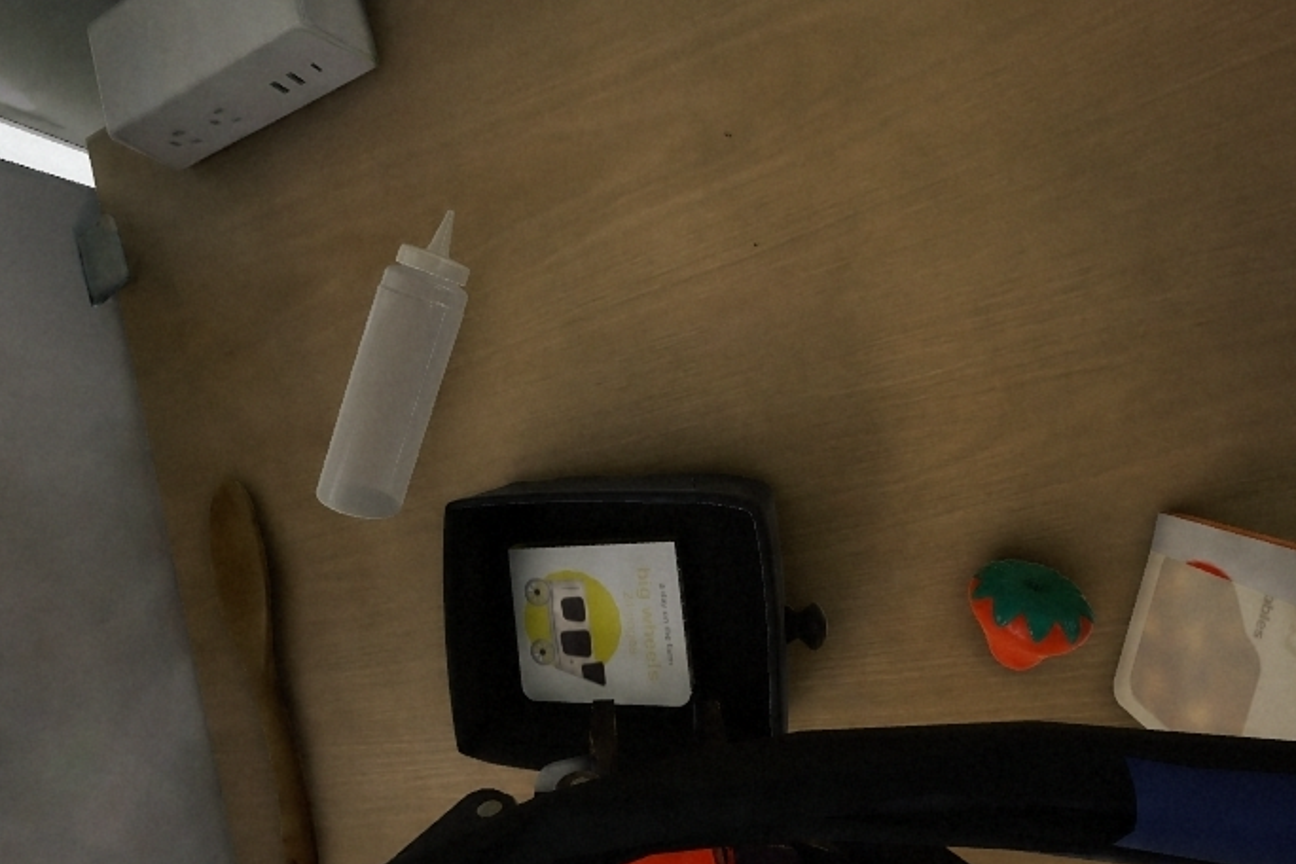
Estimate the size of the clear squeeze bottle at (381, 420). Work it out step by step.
Real size ≈ 14.9 cm
Edges: (351, 515), (429, 273)
Size in the image = √((429 - 351)² + (515 - 273)²) = 254 px
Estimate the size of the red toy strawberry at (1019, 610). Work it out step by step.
Real size ≈ 4.2 cm
Edges: (983, 626), (1075, 586)
Size in the image = √((1075 - 983)² + (626 - 586)²) = 100 px
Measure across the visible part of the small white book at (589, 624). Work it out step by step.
Real size ≈ 10.3 cm
Edges: (515, 628), (687, 620)
Size in the image = √((687 - 515)² + (628 - 620)²) = 172 px
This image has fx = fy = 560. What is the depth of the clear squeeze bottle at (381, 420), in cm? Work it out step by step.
Distance = focal length × real size / size in the image = 560 × 14.9 / 254 = 32.9 cm
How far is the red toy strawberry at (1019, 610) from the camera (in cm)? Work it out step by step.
Distance = focal length × real size / size in the image = 560 × 4.2 / 100 = 23.5 cm
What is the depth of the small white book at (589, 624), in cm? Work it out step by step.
Distance = focal length × real size / size in the image = 560 × 10.3 / 172 = 33.5 cm
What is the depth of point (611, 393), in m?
0.333
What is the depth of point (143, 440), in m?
0.459
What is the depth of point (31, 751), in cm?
35.2
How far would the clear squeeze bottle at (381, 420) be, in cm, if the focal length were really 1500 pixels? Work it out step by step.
Distance = focal length × real size / size in the image = 1500 × 14.9 / 254 = 88.0 cm
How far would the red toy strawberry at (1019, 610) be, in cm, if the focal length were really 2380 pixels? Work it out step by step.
Distance = focal length × real size / size in the image = 2380 × 4.2 / 100 = 100.0 cm
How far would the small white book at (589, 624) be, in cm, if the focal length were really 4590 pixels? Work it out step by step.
Distance = focal length × real size / size in the image = 4590 × 10.3 / 172 = 274.9 cm
